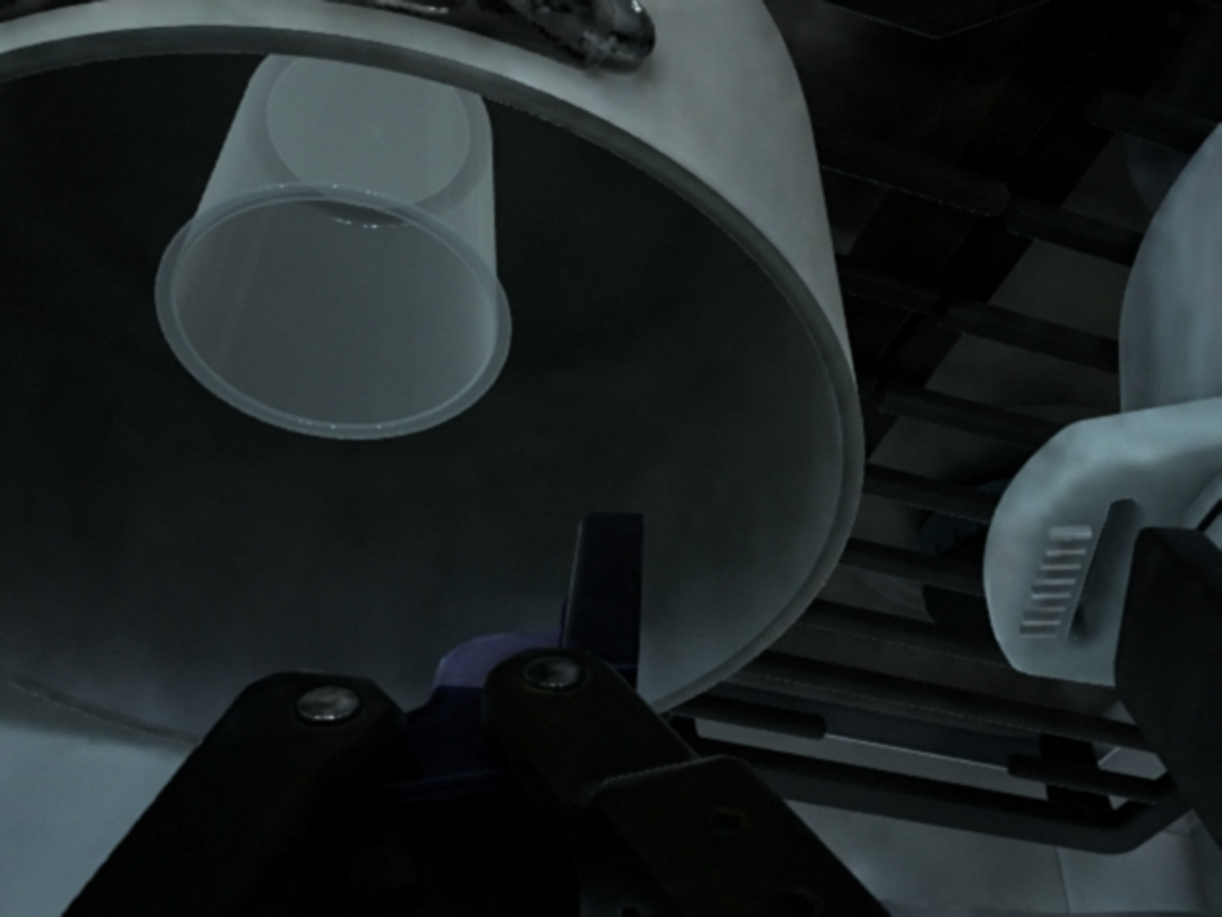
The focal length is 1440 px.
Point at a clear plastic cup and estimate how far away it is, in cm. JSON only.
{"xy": [310, 180], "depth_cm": 26.6}
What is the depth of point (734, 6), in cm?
25.9
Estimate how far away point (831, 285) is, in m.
0.246
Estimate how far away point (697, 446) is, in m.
0.352
